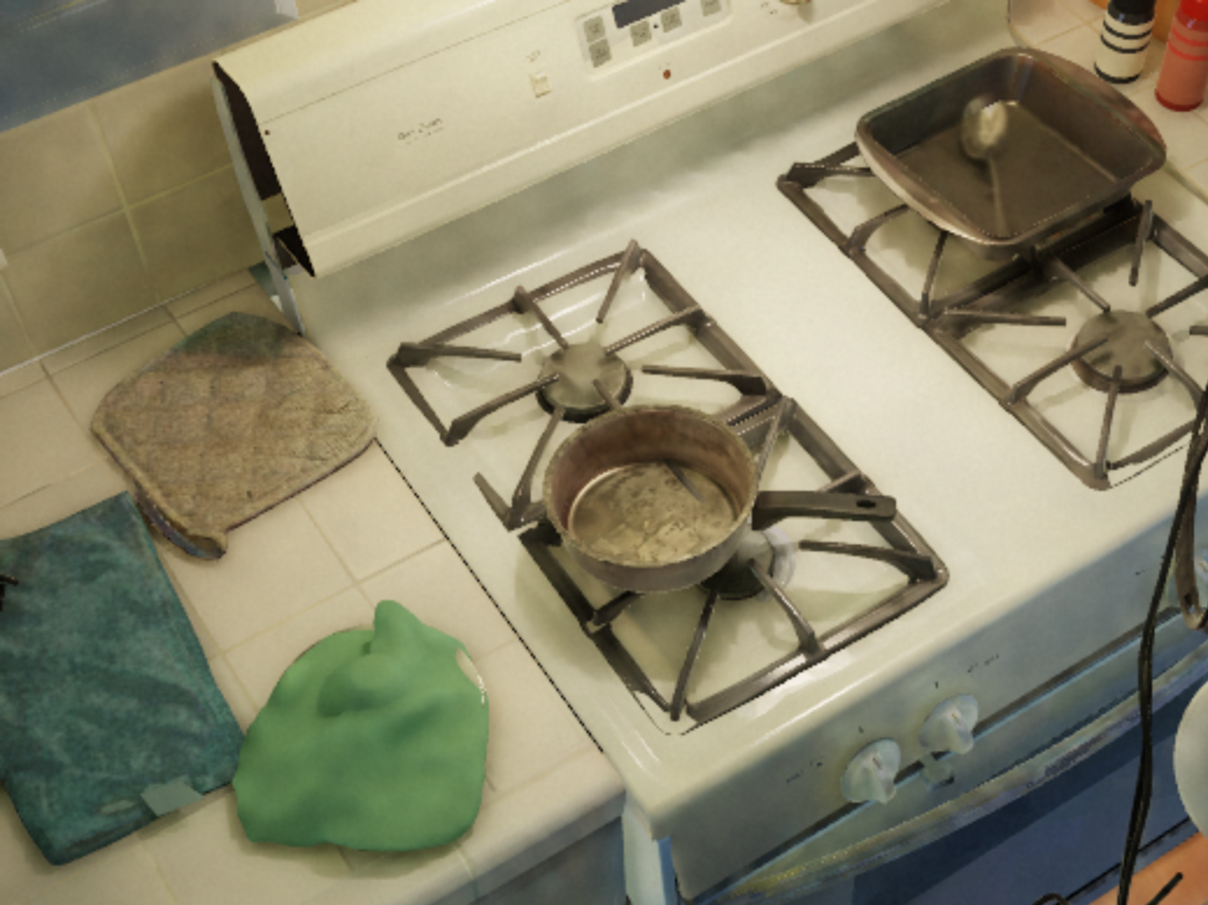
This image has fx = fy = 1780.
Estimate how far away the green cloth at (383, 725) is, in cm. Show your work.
Physical size ≈ 16.6 cm
Edge pixels: (256, 718), (488, 732)
Apparent size = √((488 - 256)² + (732 - 718)²) = 232 px
Depth = focal length · physical size / apparent size = 1780 · 16.6 / 232 = 127.4 cm
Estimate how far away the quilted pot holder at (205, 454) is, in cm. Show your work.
Physical size ≈ 19.5 cm
Edge pixels: (135, 494), (325, 357)
Apparent size = √((325 - 135)² + (494 - 357)²) = 234 px
Depth = focal length · physical size / apparent size = 1780 · 19.5 / 234 = 148.3 cm
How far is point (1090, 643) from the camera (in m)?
1.452
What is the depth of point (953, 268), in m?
1.612
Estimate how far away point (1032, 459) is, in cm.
145.4
